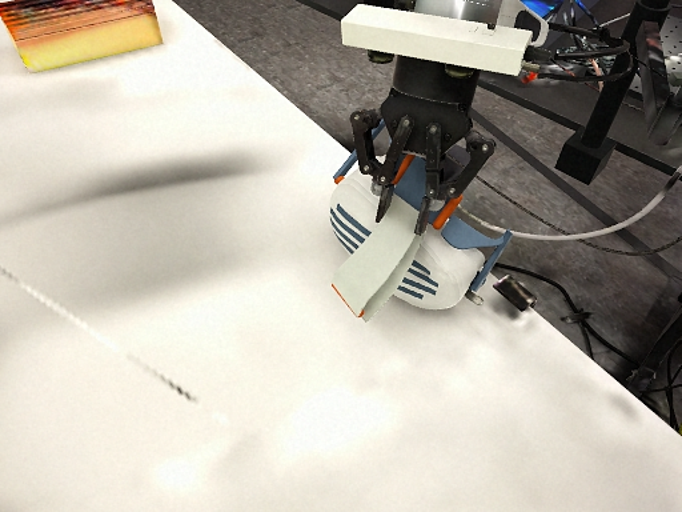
Prompt: the point at 446,282 or the rectangular block seen at 41,50 nearer to camera
Response: point at 446,282

Prompt: How much distance lies between the point at 645,340 and the rectangular block seen at 41,50, point to point (millimeters)? Digits only.
Response: 1540

Prompt: camera to the point at 424,266 distance pls
Use millimeters. Digits only.
Response: 563

Prompt: Which has the larger distance to the camera, the point at 119,24 or the point at 358,103?
Response: point at 358,103

Prompt: Okay, the point at 123,6 versus the point at 645,340: which one's closer to the camera?
Response: point at 123,6

Prompt: Where along the depth axis is the point at 542,140, counting from the camera (millimeters)? Digits only.
Response: 2041

